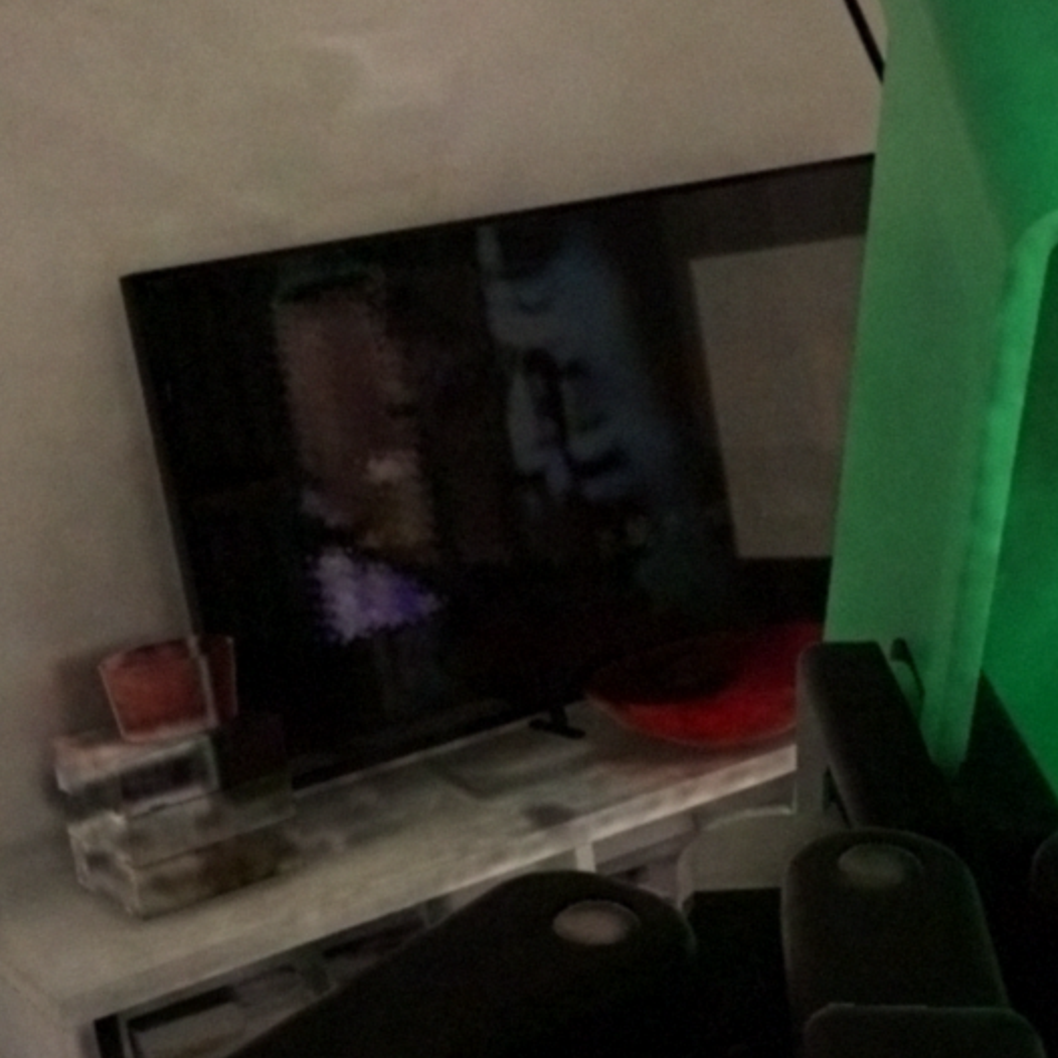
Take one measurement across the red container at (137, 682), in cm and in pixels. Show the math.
True size: about 12.4 cm
Edges: (111, 701), (234, 676)
Size in the image = sqrt((234 - 111)^2 + (701 - 676)^2) = 126 px
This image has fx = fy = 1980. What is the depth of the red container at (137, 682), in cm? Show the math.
Depth = focal length * true size / size in the image = 1980 * 12.4 / 126 = 194.9 cm
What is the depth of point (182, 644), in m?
2.067
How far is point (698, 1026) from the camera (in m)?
0.115
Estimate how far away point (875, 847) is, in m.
0.123
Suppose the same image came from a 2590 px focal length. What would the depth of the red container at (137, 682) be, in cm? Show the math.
Depth = focal length * true size / size in the image = 2590 * 12.4 / 126 = 254.9 cm
